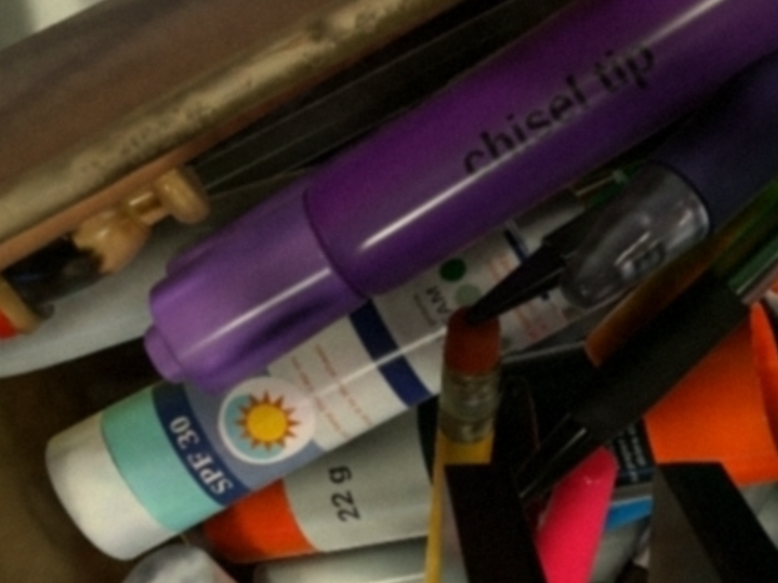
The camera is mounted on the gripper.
- in-plane offset from the gripper's centerline to the purple marker at pixel (602, 71): Right: 0.3 in, then up: 1.8 in.
- the surface at (582, 376) lateral displacement from the fingertips: Right: 0.6 in.
- the purple marker at pixel (602, 71) depth from viewpoint: 7.7 in.
- forward gap from the gripper tips along the gripper's pointing direction to the surface at (582, 376): 3.0 in.
